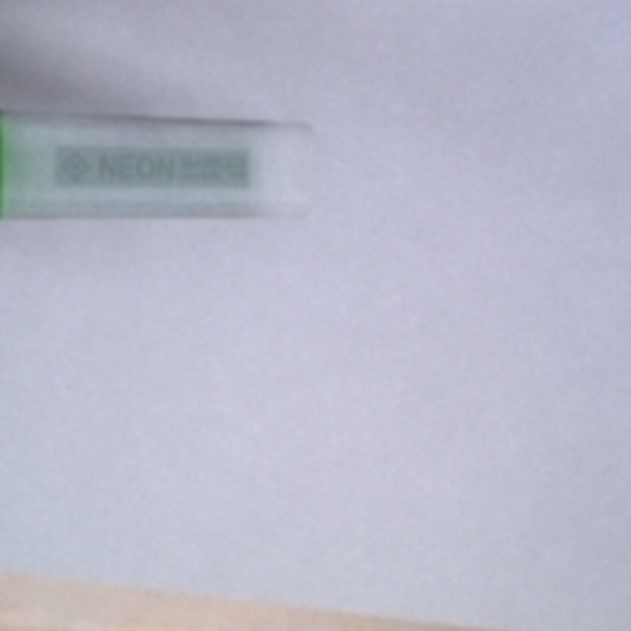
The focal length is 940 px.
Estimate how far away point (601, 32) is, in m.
0.39
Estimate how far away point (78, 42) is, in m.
0.30
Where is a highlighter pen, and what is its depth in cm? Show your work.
Pixel: (129, 157)
Edges: (2, 165), (314, 165)
Apparent size = 314 - 2 = 312 px
Physical size ~ 7.3 cm
Distance from the camera = focal length * physical size / apparent size = 940 * 7.3 / 312 = 22.0 cm
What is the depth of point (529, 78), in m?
0.38
